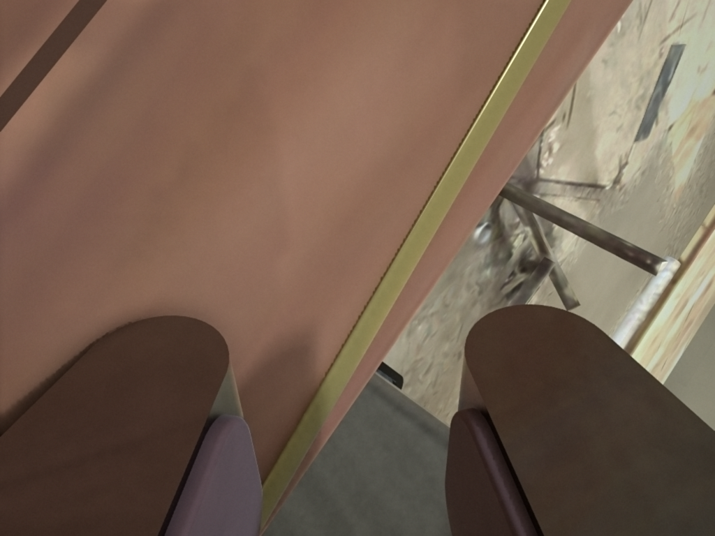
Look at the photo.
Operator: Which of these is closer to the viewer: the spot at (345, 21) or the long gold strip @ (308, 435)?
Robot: spot at (345, 21)
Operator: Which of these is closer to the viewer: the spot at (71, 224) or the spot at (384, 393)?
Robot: spot at (71, 224)
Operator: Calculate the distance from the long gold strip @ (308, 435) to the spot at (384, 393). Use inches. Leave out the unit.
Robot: 9
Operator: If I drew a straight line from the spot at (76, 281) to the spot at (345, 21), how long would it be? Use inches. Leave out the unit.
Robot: 2
